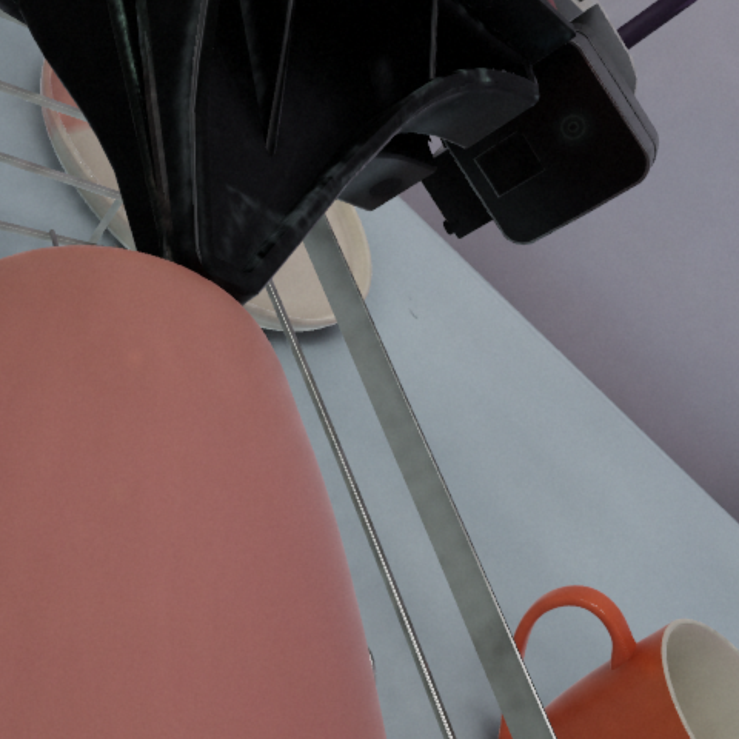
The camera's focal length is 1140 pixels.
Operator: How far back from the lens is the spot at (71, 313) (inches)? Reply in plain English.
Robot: The estimated depth of the spot at (71, 313) from the camera is 5.1 in.
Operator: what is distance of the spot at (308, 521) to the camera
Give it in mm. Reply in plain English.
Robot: The spot at (308, 521) has a depth from the camera of 124 mm.
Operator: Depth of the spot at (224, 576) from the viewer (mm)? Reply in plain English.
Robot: The camera sees the spot at (224, 576) at a depth of 105 mm.
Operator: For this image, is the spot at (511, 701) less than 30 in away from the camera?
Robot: Yes
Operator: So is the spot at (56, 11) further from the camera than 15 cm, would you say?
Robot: Yes
